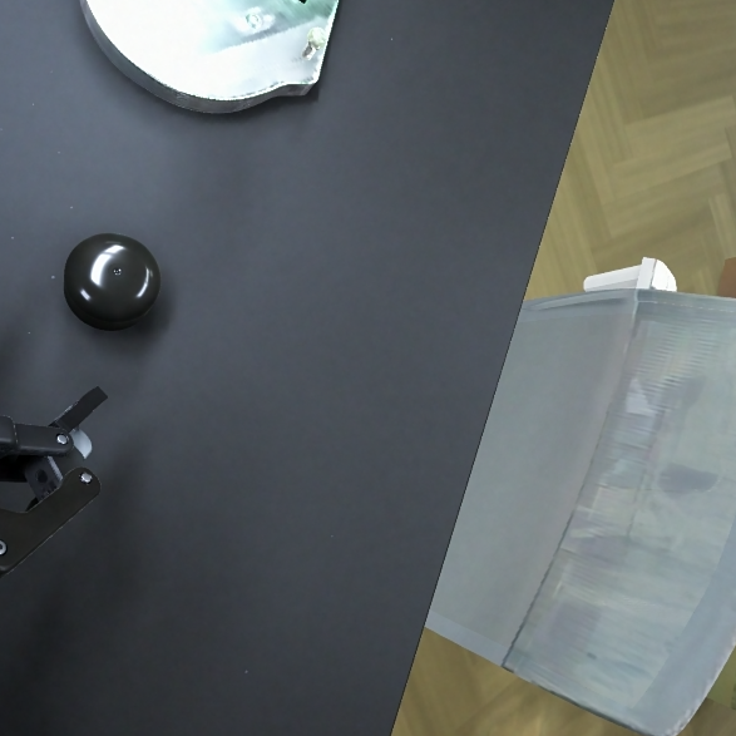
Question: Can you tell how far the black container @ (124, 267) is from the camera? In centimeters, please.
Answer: About 31.2 centimeters

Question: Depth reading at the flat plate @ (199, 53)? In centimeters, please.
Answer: About 37.3 centimeters

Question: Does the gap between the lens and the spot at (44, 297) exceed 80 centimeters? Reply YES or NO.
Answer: NO

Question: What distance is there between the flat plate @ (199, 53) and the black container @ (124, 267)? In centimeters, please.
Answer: About 16.4 centimeters

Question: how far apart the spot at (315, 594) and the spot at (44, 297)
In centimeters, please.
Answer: About 26.5 centimeters

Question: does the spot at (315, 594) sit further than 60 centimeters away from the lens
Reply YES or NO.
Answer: NO

